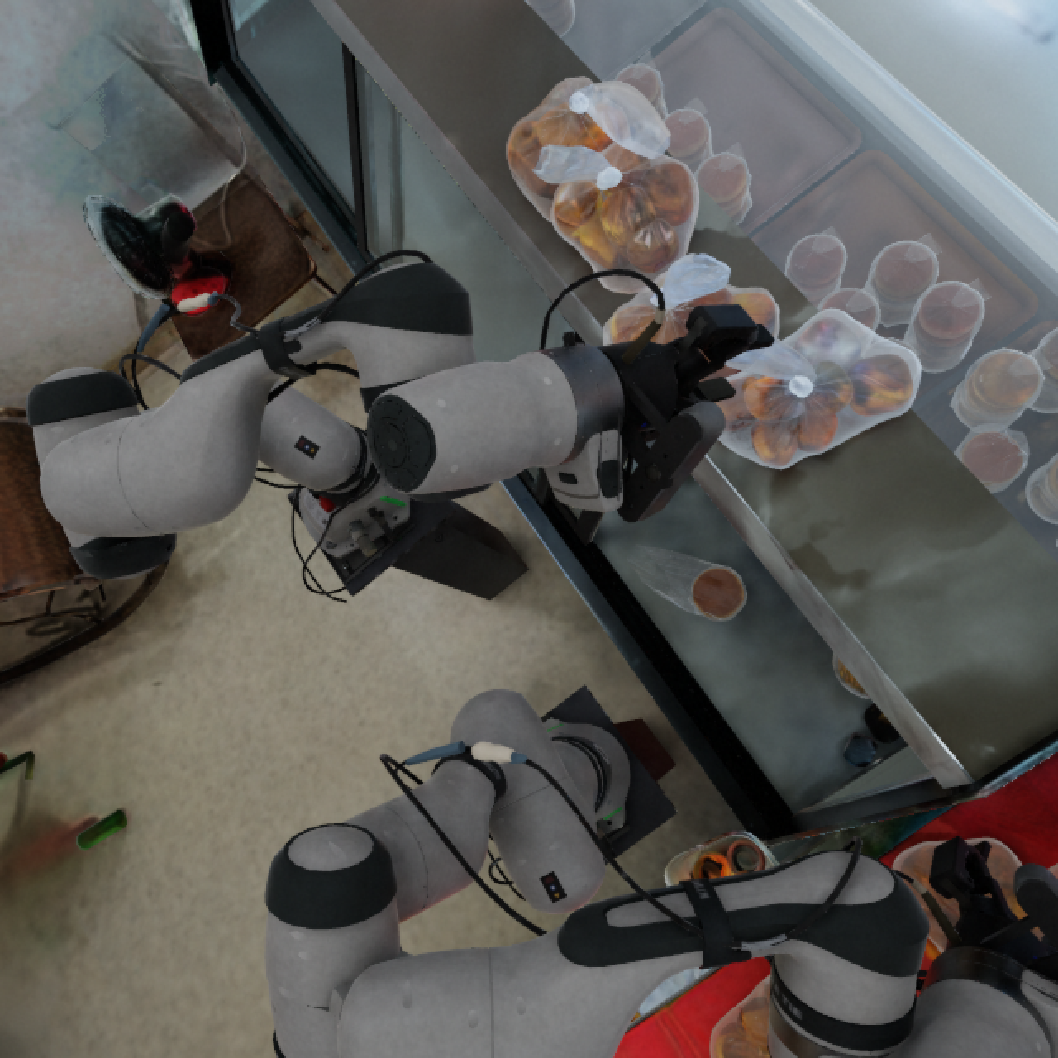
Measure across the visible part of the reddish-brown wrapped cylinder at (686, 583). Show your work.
True span: about 18.1 cm
Edge pixels: (629, 566), (745, 601)
Apparent span = sqrt((745 - 629)^2 + (601 - 566)^2) = 121 px
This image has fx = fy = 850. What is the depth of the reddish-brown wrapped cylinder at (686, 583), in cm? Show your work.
Depth = focal length * true span / apparent span = 850 * 18.1 / 121 = 127.1 cm
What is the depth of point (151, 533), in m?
0.758
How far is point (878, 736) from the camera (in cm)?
120.8
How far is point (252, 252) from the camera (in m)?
2.130
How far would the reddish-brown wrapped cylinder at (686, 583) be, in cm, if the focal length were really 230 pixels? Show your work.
Depth = focal length * true span / apparent span = 230 * 18.1 / 121 = 34.4 cm
